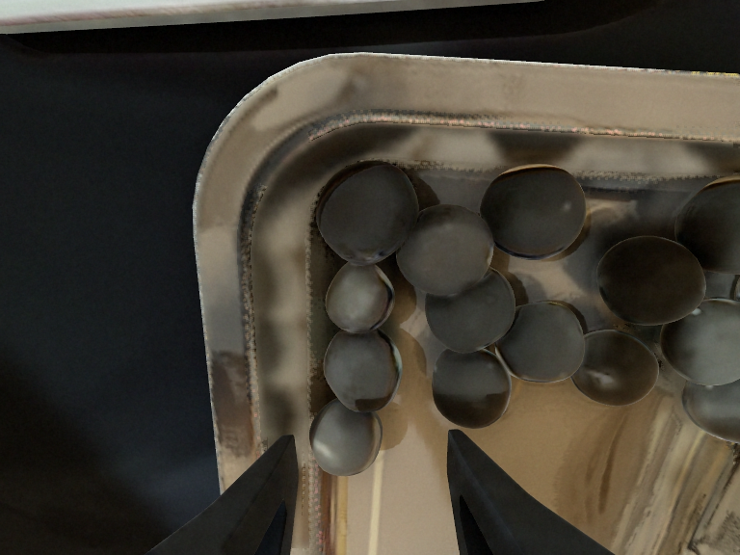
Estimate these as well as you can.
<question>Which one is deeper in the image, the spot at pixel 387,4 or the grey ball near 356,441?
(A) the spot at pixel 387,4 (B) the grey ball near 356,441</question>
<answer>(B) the grey ball near 356,441</answer>
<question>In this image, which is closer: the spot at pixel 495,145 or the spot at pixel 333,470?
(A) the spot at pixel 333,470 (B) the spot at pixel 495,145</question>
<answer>(B) the spot at pixel 495,145</answer>
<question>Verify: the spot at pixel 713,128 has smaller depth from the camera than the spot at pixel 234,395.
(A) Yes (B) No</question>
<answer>(A) Yes</answer>
